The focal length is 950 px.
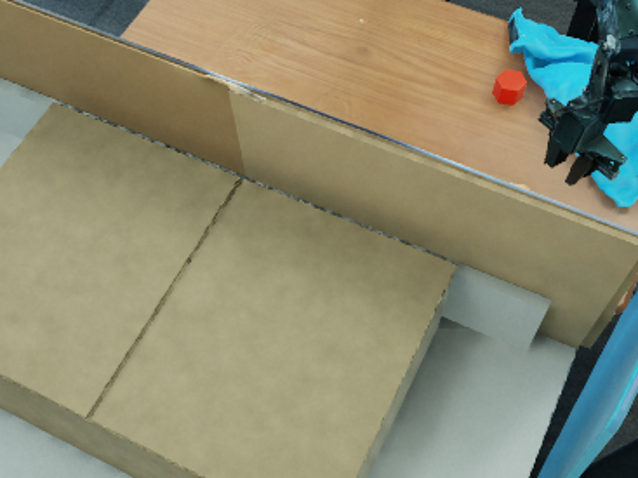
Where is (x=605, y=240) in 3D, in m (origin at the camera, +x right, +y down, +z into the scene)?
(0.253, 0.002, 0.866)

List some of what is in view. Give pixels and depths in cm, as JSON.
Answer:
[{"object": "cardboard panel", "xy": [555, 258], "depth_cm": 93.4}, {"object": "cardboard shipping box", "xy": [141, 367], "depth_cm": 91.5}]

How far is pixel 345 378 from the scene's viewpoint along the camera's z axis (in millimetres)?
917

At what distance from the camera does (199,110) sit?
3.268 feet

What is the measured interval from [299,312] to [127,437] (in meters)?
0.210

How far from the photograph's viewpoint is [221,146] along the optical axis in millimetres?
1049

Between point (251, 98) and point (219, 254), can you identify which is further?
point (219, 254)

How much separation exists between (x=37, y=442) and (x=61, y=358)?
0.491 ft

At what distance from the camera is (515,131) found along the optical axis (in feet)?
3.666

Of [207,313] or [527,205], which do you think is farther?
[207,313]

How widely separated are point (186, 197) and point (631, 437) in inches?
39.47

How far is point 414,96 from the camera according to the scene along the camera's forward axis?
3.747ft

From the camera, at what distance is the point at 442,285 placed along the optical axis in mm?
976

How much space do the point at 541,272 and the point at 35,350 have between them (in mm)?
510

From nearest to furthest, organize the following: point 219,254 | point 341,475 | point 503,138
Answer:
point 341,475
point 219,254
point 503,138

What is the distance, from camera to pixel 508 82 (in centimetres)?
112.0

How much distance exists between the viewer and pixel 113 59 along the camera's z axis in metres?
0.983

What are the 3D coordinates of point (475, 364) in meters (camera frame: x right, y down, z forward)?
(0.175, 0.141, 1.081)
